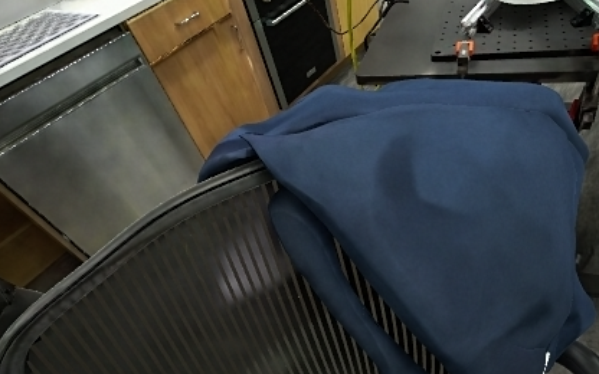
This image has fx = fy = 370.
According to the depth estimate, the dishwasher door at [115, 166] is 1.43m from the camera.
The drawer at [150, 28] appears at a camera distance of 1.43m.
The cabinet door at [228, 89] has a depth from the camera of 1.76m.
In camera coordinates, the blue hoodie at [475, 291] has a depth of 0.28m.
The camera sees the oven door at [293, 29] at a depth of 1.96m.
